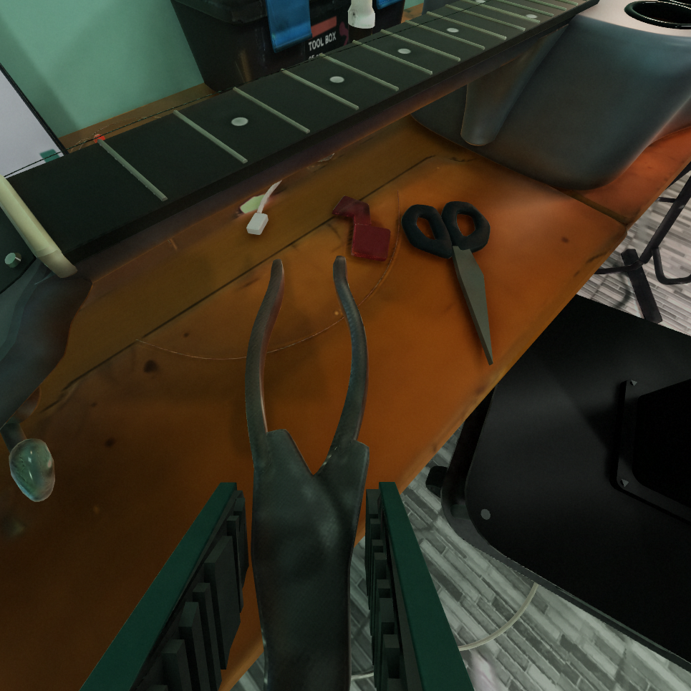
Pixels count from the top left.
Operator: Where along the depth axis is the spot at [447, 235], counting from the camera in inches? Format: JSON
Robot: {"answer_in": 9.0}
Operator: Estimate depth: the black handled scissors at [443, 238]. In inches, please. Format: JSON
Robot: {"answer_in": 9.0}
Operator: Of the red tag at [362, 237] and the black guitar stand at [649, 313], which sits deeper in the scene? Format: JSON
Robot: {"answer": "black guitar stand"}
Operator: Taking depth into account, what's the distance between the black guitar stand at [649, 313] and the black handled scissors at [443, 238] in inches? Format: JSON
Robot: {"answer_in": 46.6}
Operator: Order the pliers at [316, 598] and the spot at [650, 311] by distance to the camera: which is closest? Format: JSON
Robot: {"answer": "pliers at [316, 598]"}
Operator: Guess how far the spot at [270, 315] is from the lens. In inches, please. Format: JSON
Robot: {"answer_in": 4.1}
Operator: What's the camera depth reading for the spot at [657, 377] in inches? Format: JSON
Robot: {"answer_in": 19.1}
